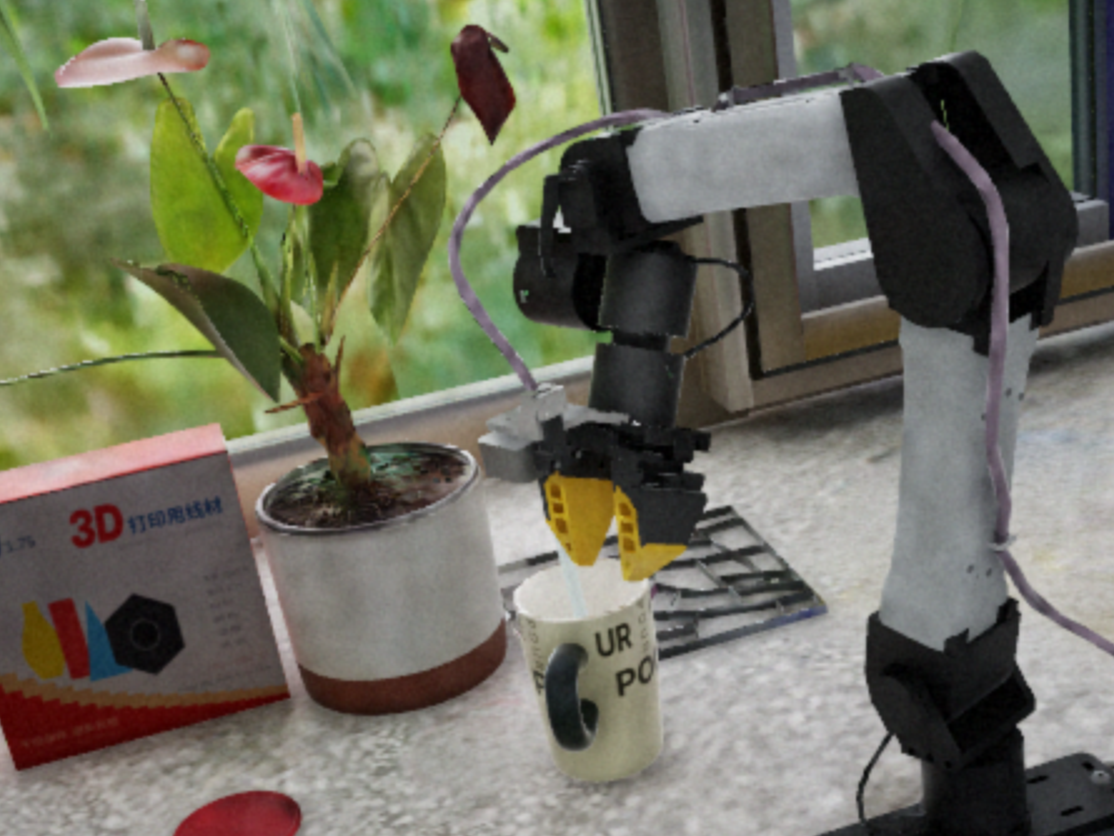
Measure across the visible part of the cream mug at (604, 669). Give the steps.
Real size ~ 8.5 cm
Edge pixels: (530, 679), (657, 662)
Apparent size = sqrt((657 - 530)**2 + (679 - 662)**2) = 128 px
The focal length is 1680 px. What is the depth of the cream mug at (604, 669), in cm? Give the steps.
Depth = focal length * real size / apparent size = 1680 * 8.5 / 128 = 111.6 cm
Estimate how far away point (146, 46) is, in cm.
112.1
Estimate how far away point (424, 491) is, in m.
1.25
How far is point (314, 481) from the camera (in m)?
1.30
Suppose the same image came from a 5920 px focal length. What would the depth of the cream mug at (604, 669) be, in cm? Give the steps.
Depth = focal length * real size / apparent size = 5920 * 8.5 / 128 = 393.1 cm
